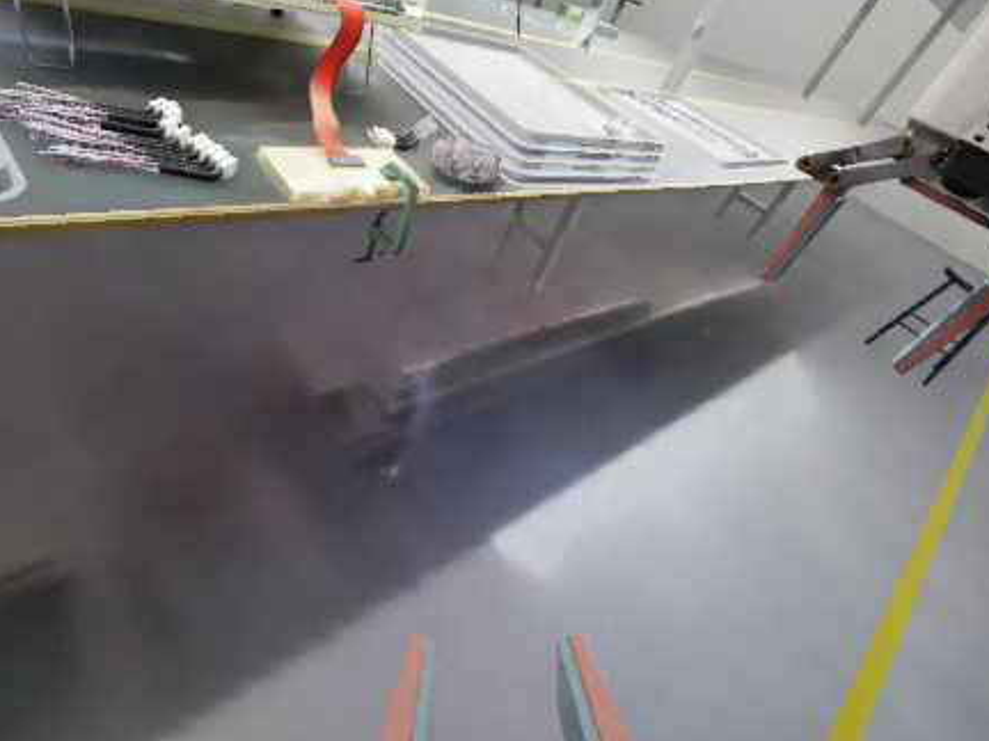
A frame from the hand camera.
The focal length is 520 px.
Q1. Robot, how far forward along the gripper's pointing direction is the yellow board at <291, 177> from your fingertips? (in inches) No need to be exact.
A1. 12 inches.

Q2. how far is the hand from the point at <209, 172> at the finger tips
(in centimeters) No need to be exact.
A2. About 41 centimeters.

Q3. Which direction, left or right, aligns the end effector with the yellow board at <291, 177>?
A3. The yellow board at <291, 177>? left.

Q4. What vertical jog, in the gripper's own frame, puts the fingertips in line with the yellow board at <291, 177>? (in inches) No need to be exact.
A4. Move the gripper 9 inches up.

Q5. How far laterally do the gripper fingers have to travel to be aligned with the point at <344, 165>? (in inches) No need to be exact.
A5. For the point at <344, 165>: 5 inches left.

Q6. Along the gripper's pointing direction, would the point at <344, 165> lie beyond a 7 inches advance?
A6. Yes

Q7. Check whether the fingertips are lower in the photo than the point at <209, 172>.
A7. Yes.

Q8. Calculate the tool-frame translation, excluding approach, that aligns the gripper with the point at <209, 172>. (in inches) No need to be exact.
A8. Shift 8 inches left and 9 inches up.

